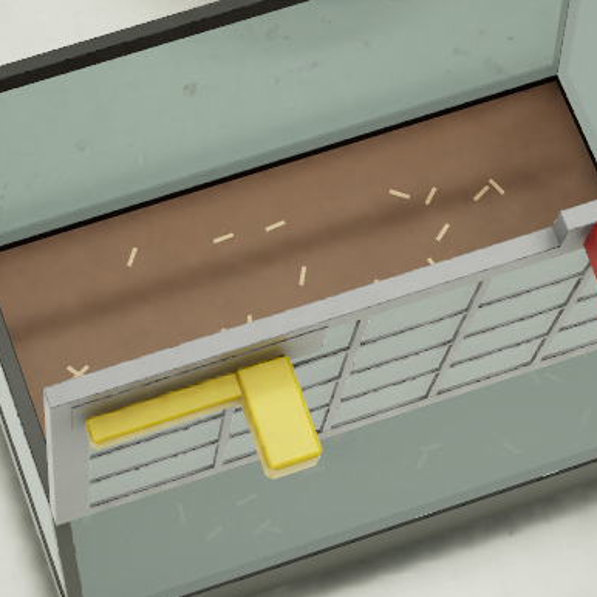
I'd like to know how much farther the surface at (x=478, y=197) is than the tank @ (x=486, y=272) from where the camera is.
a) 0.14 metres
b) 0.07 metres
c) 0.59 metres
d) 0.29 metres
d

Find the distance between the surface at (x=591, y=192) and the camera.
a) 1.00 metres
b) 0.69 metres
a

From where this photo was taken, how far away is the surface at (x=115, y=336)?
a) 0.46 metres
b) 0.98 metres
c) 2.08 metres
b

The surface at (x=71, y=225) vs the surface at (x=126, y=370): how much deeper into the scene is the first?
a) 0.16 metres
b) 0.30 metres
b

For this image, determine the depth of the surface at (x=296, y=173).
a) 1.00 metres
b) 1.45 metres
a

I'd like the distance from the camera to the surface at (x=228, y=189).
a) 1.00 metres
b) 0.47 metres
a

